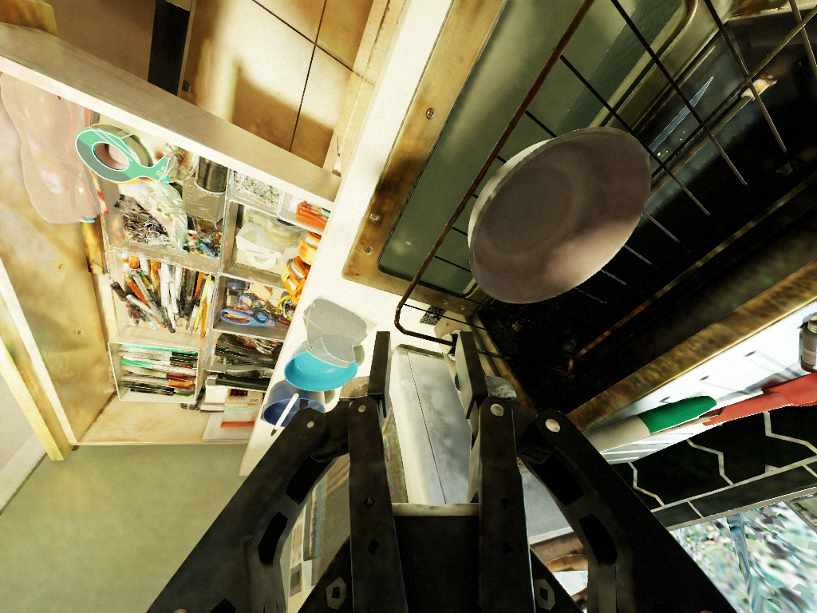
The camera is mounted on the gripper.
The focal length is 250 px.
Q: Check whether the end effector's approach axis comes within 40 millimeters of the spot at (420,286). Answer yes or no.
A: No
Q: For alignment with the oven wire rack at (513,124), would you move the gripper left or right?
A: Right
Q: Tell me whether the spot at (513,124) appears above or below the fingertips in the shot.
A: Above
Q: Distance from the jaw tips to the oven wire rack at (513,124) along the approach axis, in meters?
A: 0.096 meters
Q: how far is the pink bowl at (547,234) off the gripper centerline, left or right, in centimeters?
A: Right: 10.7 centimeters
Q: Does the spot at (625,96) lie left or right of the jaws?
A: Right
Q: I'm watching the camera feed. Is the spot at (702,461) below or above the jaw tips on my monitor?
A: Below
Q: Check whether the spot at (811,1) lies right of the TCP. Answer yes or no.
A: Yes
